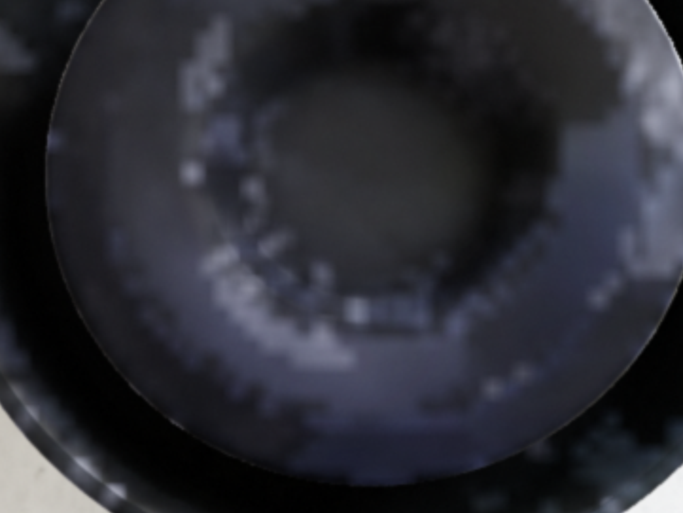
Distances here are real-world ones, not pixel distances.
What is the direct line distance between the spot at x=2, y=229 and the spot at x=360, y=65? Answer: around 0.065 m
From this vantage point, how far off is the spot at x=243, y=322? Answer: around 0.150 m
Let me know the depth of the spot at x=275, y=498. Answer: around 0.168 m
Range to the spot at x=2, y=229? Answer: around 0.167 m
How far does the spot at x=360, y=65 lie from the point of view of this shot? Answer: around 0.170 m
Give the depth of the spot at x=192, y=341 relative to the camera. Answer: around 0.148 m
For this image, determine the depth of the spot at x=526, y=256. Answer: around 0.154 m
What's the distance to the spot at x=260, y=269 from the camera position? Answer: around 0.157 m
